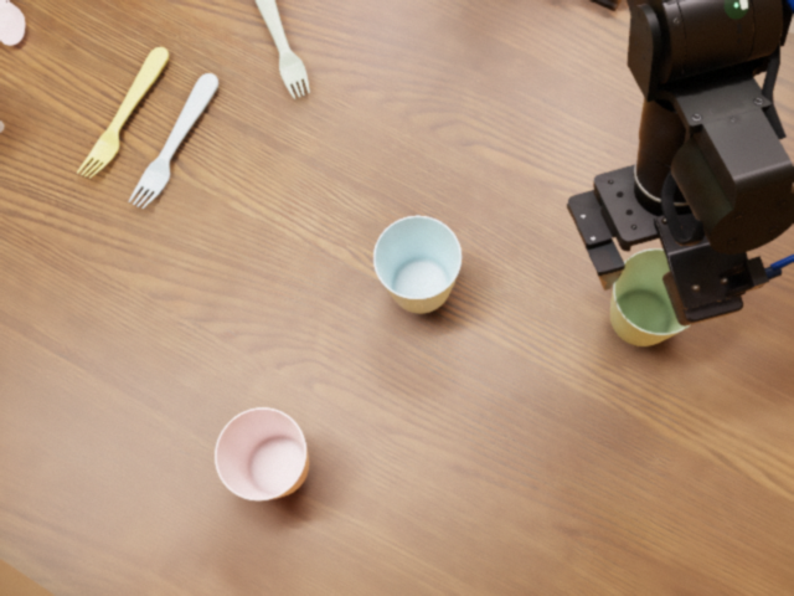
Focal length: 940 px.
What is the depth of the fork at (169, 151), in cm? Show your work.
Actual size: about 15.7 cm
Opposite edges: (138, 207), (214, 75)
Size in pixels = sqrt((214 - 138)^2 + (207 - 75)^2) = 152 px
Distance from the camera = focal length * actual size / size in pixels = 940 * 15.7 / 152 = 97.1 cm
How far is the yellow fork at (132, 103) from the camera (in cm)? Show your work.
Actual size: about 15.2 cm
Opposite edges: (90, 173), (166, 49)
Size in pixels = sqrt((166 - 90)^2 + (173 - 49)^2) = 145 px
Distance from the camera = focal length * actual size / size in pixels = 940 * 15.2 / 145 = 98.5 cm
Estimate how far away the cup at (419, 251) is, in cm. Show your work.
Actual size: about 8.1 cm
Opposite edges: (395, 302), (436, 219)
Size in pixels = sqrt((436 - 395)^2 + (302 - 219)^2) = 93 px
Distance from the camera = focal length * actual size / size in pixels = 940 * 8.1 / 93 = 81.9 cm
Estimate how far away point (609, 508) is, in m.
0.822
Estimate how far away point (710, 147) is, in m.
0.549
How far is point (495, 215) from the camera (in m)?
0.906
